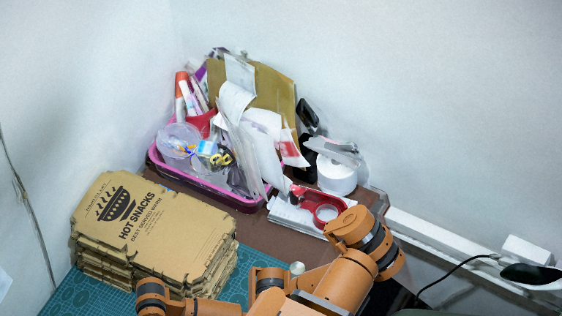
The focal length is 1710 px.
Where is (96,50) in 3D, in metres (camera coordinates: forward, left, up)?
(4.130, 0.446, 0.260)

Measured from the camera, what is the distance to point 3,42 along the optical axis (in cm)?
369.8

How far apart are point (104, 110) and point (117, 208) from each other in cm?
25.0

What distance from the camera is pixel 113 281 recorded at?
14.381 feet

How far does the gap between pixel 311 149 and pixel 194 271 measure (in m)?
0.501

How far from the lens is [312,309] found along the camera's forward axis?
142.21 inches

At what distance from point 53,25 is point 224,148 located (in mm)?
713

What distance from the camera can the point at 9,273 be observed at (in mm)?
4144

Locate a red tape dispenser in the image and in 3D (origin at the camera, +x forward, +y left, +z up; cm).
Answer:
(312,202), at (448.2, -8.3, -11.8)

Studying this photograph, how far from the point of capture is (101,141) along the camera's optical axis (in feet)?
14.272

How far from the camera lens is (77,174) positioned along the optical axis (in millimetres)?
4289

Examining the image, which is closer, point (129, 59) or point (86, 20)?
point (86, 20)

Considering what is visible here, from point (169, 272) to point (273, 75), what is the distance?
1.874 ft

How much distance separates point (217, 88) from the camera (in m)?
4.519

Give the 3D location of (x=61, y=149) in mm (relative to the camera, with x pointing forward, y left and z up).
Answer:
(4152, 533, 20)

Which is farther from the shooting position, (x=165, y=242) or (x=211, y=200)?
(x=211, y=200)

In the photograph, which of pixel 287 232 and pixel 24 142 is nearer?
pixel 24 142

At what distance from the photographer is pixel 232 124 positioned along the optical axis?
4430mm

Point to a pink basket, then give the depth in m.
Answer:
[235, 196], 4.439 m
